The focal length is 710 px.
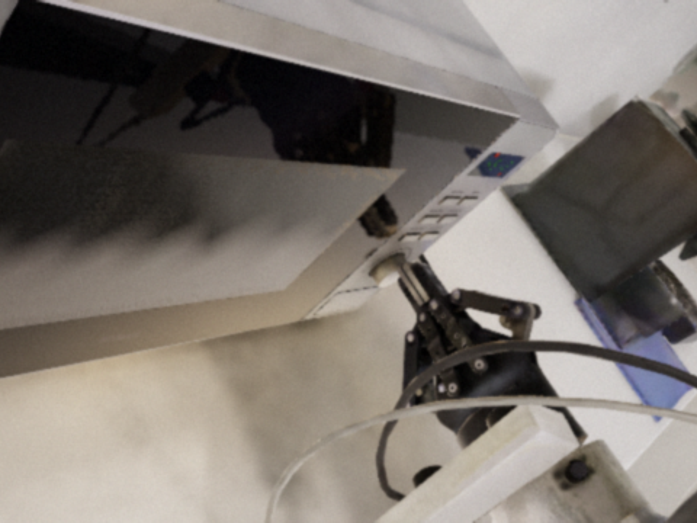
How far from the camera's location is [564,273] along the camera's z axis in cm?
104.8

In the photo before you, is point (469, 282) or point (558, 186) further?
point (558, 186)

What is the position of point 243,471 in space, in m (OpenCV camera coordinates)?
(-0.068, 0.137, 0.471)

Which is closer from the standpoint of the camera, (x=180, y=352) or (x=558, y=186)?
(x=180, y=352)

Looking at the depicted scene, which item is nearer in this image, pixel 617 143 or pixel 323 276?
pixel 323 276

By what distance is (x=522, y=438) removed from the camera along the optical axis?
1.203 feet

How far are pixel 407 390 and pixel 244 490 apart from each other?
15.1 cm

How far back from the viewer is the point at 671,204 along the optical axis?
0.95m

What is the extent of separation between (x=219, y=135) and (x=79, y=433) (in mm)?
215

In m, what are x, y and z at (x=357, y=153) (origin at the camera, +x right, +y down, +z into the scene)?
(0.005, -0.057, 0.375)

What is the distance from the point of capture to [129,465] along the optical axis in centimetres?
42.3

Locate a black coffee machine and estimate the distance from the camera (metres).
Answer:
(612, 185), 0.995 metres

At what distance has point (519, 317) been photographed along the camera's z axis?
0.47 m

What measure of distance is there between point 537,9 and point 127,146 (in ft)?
2.90

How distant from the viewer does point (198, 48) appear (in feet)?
0.81

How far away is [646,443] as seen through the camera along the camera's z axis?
35.09 inches

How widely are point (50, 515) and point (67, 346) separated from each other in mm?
87

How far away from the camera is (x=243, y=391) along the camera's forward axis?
0.51 m
